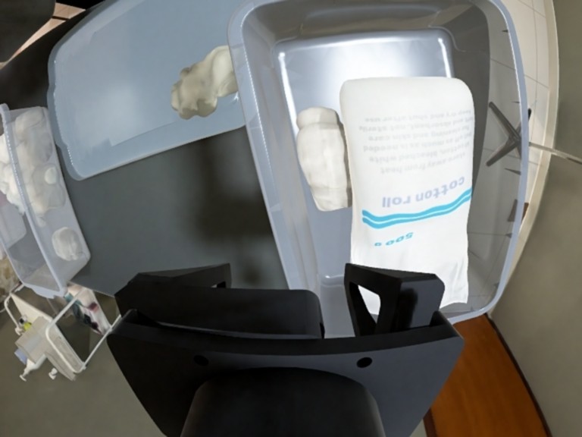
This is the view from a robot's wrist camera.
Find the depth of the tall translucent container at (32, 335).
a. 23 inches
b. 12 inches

a

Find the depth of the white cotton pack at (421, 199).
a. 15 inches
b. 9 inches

b

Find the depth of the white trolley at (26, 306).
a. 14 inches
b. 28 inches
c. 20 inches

b

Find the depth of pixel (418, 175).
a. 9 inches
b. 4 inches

a

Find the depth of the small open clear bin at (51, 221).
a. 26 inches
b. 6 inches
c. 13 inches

c

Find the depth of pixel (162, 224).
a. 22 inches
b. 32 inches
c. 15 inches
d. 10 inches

c

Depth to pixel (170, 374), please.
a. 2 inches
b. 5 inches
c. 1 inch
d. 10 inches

a

